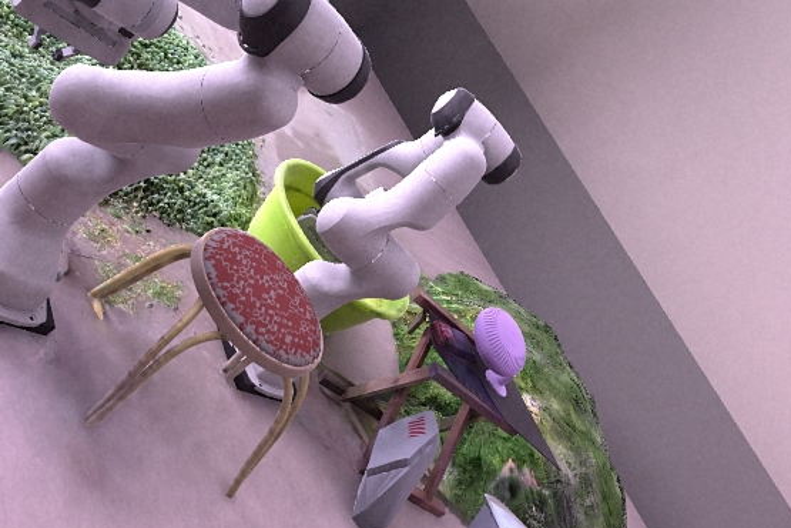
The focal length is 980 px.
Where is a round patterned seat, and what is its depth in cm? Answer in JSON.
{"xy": [267, 321], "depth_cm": 164.1}
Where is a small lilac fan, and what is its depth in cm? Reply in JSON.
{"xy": [493, 327], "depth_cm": 214.0}
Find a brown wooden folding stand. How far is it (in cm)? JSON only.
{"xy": [352, 396], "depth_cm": 228.1}
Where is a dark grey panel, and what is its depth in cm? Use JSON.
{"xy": [523, 423], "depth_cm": 225.5}
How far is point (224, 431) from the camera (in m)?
1.861
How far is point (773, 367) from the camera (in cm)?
360.0
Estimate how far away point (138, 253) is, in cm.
195.9
